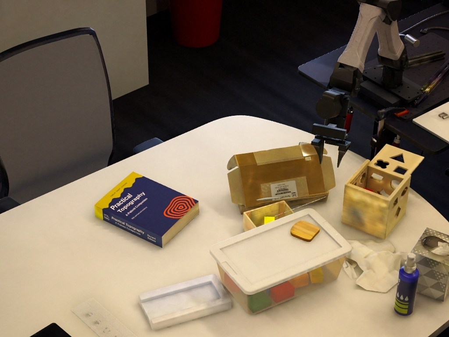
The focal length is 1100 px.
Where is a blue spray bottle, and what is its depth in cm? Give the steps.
Pixel: (405, 300)
Endpoints: (396, 289), (416, 292)
Size in the image = √((416 - 396)² + (292 - 289)²) = 20 px
Physical size ≈ 5.0 cm
Depth = focal length · physical size / size in the image = 1100 · 5.0 / 20 = 275.0 cm
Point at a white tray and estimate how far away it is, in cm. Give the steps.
Pixel: (187, 306)
Endpoints: (144, 313), (224, 290)
Size in the image = √((224 - 144)² + (313 - 290)²) = 83 px
Physical size ≈ 22.1 cm
Depth = focal length · physical size / size in the image = 1100 · 22.1 / 83 = 292.9 cm
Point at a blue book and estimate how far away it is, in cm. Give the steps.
Pixel: (143, 198)
Endpoints: (109, 191), (184, 226)
Size in the image = √((184 - 109)² + (226 - 191)²) = 83 px
Physical size ≈ 24.9 cm
Depth = focal length · physical size / size in the image = 1100 · 24.9 / 83 = 330.0 cm
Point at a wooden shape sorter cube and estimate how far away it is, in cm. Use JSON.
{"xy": [377, 215], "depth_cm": 307.2}
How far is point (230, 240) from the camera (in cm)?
291.4
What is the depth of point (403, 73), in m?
3.507
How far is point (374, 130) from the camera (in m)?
3.508
